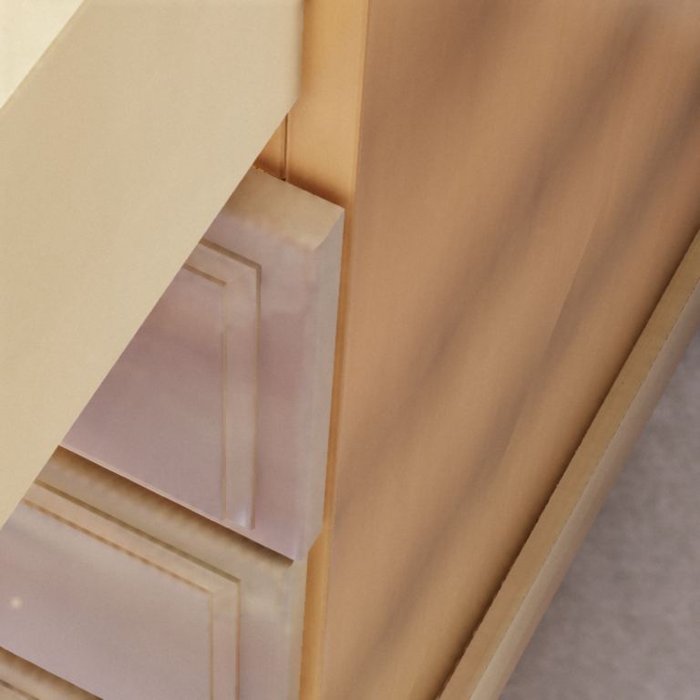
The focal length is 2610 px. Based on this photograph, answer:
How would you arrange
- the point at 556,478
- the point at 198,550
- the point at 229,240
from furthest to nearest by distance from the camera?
the point at 556,478, the point at 198,550, the point at 229,240

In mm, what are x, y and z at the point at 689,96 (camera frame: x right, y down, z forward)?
(126, -94, 970)

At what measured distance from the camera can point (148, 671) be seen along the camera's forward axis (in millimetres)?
789

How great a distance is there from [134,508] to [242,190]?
0.531 ft

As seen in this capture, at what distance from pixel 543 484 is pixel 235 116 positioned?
0.550 meters

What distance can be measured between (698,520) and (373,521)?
18.47 inches

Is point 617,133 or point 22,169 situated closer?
point 22,169

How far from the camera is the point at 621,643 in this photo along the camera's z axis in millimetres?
1172

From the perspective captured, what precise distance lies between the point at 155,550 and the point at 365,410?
0.080 meters

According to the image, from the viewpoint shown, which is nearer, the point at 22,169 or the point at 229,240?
the point at 22,169

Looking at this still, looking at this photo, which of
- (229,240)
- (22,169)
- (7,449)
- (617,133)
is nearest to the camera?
(22,169)

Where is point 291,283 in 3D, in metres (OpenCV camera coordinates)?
(-0.013, -0.015, 0.592)

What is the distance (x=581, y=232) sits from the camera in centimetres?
88.0

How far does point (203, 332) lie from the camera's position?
61.5 cm

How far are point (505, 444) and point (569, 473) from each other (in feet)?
0.551

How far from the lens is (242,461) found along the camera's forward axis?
2.178ft

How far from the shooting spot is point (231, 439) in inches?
25.77

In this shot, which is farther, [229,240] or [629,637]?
[629,637]

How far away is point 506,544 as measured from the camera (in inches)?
40.77

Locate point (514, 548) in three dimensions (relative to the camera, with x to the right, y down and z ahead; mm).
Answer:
(67, 81, 1061)

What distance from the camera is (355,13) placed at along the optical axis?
0.532m

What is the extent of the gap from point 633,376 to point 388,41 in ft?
1.907

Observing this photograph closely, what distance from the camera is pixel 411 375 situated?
0.725 metres
